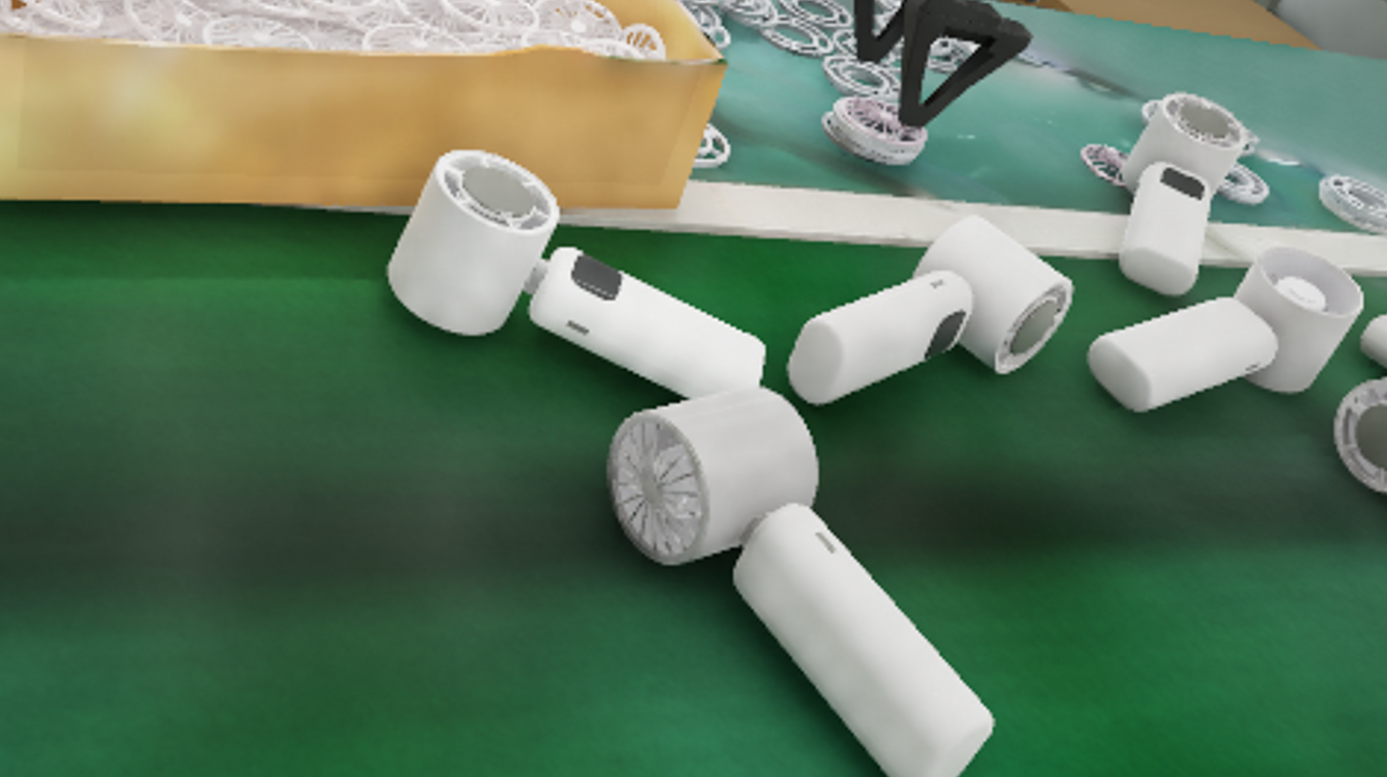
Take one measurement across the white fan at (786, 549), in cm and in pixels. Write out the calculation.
True size ≈ 15.0 cm
Edge pixels: (647, 410), (981, 744)
Size in pixels = sqrt((981 - 647)^2 + (744 - 410)^2) = 472 px
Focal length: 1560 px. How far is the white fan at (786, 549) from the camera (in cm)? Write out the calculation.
Depth = focal length * true size / size in pixels = 1560 * 15.0 / 472 = 49.6 cm
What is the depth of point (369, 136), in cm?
66.6
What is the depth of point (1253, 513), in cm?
69.7
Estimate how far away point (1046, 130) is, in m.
1.001
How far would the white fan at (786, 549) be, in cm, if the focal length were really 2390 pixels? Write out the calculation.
Depth = focal length * true size / size in pixels = 2390 * 15.0 / 472 = 76.0 cm
